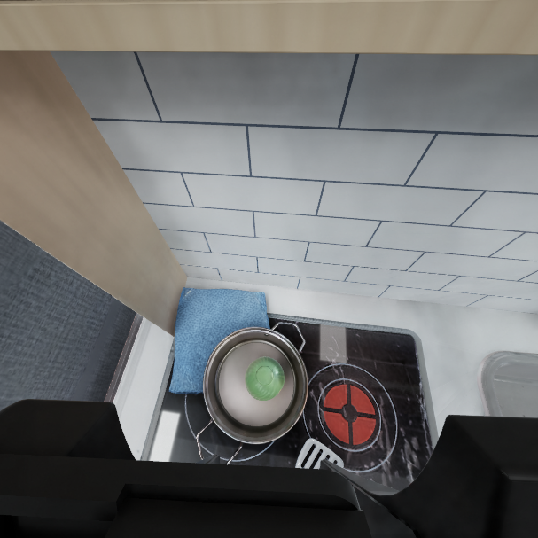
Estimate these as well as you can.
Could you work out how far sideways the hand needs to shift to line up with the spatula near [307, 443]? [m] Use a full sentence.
The lateral move that lines the hand up with the spatula near [307, 443] is 0.04m right.

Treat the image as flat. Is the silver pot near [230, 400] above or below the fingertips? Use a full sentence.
The silver pot near [230, 400] appears above the fingertips in the image.

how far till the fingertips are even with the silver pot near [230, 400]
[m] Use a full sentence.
Looking down the gripper's axis, the fingertips are behind the silver pot near [230, 400] by 0.12m.

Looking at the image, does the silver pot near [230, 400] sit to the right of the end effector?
No

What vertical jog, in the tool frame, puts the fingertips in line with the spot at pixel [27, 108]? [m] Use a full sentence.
For the arm to point straight at the spot at pixel [27, 108], its up/down shift in the tool frame is 0.17m up.

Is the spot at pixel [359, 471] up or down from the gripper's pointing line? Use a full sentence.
To aim directly at the spot at pixel [359, 471], the end effector must shift, in its own frame, down.

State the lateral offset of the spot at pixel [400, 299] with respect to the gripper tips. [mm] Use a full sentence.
Lining my fingers up with the spot at pixel [400, 299] takes a sideways move of 161mm right.

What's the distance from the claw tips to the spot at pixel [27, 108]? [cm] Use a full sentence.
The spot at pixel [27, 108] sits 20cm from the gripper's fingertips.

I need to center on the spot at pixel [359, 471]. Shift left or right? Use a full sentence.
Aligning the TCP with the spot at pixel [359, 471] requires a shift to the right.

